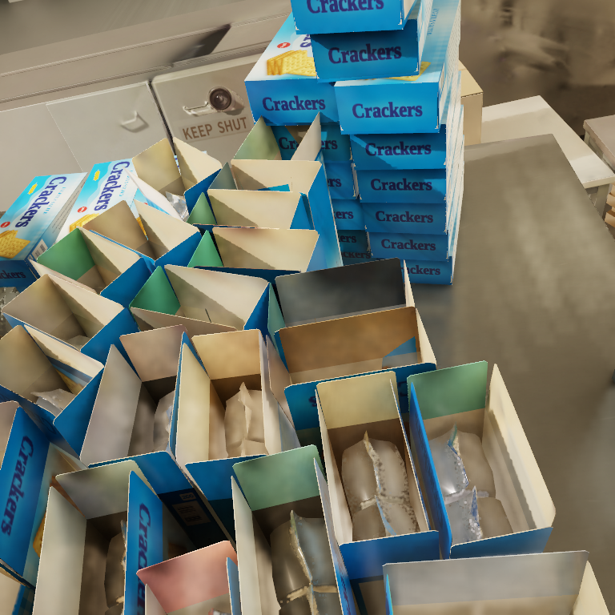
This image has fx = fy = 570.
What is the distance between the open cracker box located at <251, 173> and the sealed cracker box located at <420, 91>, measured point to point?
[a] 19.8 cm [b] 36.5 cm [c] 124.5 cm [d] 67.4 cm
a
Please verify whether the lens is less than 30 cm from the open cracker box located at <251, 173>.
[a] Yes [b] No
b
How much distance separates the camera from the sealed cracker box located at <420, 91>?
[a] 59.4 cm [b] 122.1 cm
a
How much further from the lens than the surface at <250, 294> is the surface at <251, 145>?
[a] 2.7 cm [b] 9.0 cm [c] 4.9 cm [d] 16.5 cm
d
